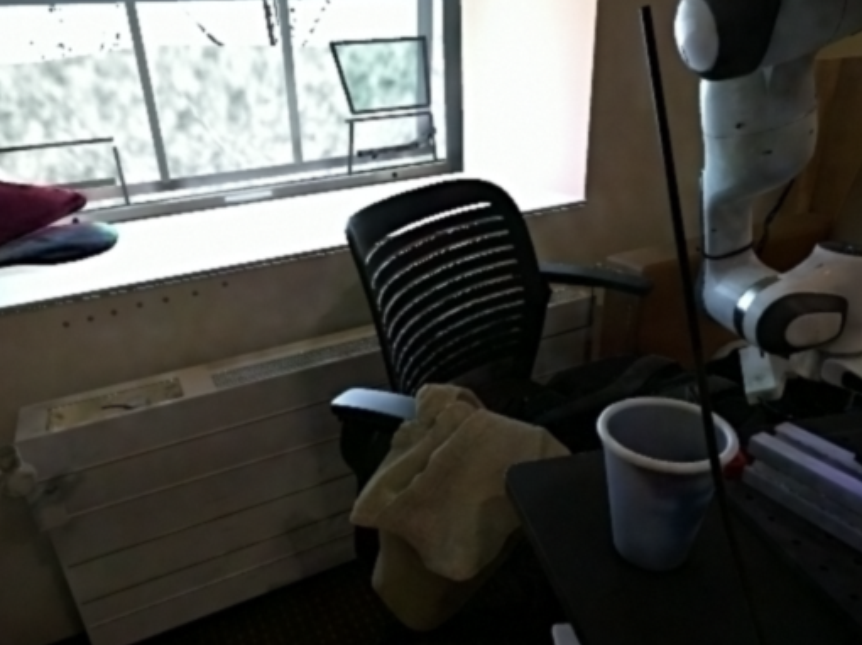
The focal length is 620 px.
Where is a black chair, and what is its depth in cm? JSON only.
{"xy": [370, 443], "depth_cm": 76.5}
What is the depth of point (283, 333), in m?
1.148
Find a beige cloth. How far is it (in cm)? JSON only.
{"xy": [458, 470], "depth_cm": 63.8}
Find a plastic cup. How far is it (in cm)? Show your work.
Position in the image: (649, 478)
Opposite edges: (646, 397), (672, 568)
Apparent span = √((672 - 646)² + (568 - 397)²) = 173 px
Actual span ≈ 12.0 cm
Depth = focal length · actual span / apparent span = 620 · 12.0 / 173 = 43.0 cm
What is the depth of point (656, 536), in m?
0.422
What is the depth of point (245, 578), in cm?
116.9
